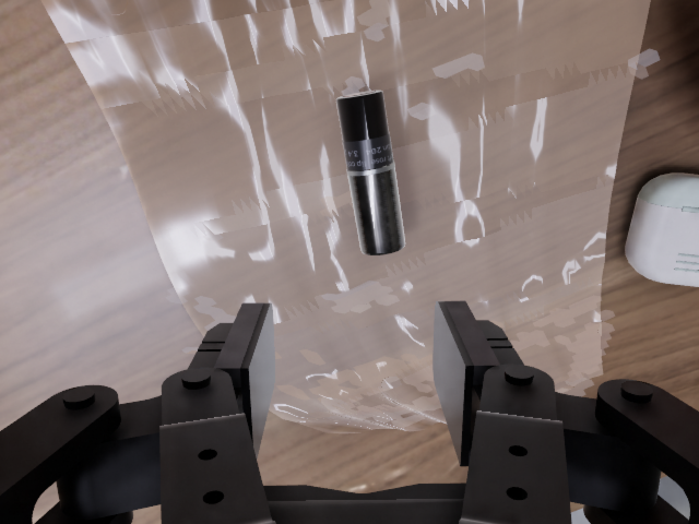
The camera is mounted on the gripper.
> what is distance between the spot at (x=82, y=342) and the small black cylinder near (x=371, y=159)
Don't use digits.
one hundred fifty-one millimetres
> Can you tell how much farther the camera is from the spot at (x=3, y=320) than from the small black cylinder near (x=371, y=159)? Don't use digits.
forty millimetres
> Between the spot at (x=60, y=276) and the spot at (x=212, y=454), which is nearer the lens?
the spot at (x=212, y=454)
> distance camera the spot at (x=76, y=305)
Don't use digits.
two hundred eighty-two millimetres
